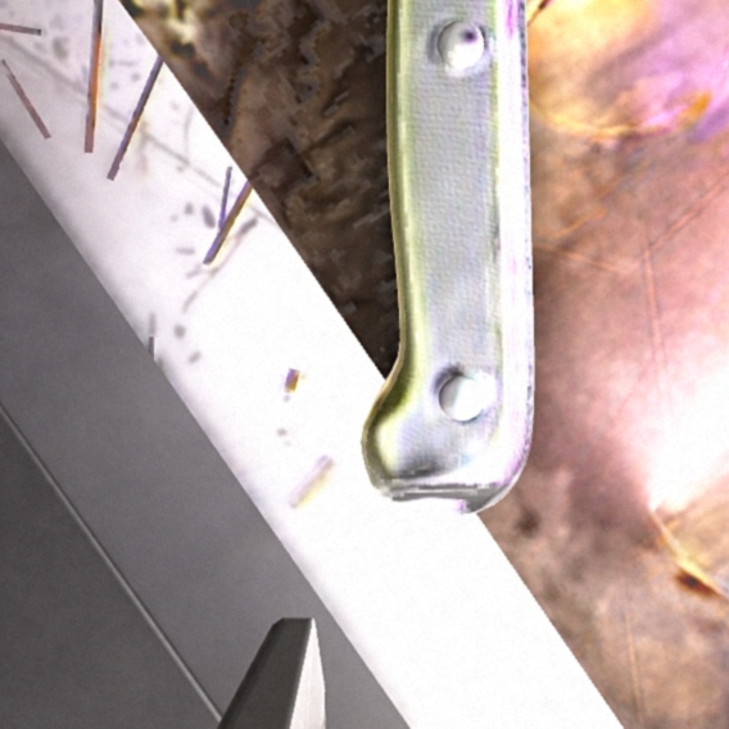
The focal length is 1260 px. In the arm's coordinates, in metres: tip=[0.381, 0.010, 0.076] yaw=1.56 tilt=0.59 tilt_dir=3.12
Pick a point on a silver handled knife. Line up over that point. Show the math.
Silver handled knife: at (475, 433)
Where the gripper would land: (526, 444)
Error right in the picture: about -0.008 m
Error up in the picture: about 0.006 m
Picture right, in the arm's axes = (cos(yaw), sin(yaw)) = (cos(1.56), sin(1.56)) = (0.011, 1.000)
Picture up, in the arm's axes = (-sin(yaw), cos(yaw)) = (-1.000, 0.011)
Move = error right * picture right + error up * picture up = -0.008 * (0.011, 1.000) + 0.006 * (-1.000, 0.011) = (-0.006, -0.008) m
Goal = tip + move = (0.381, 0.010) + (-0.006, -0.008) = (0.375, 0.002) m
Length of the move = sqrt((-0.006)^2 + (-0.008)^2) = 0.010 m
Lined up before moving (within 0.02 m)? 0.010 < 0.02, so yes
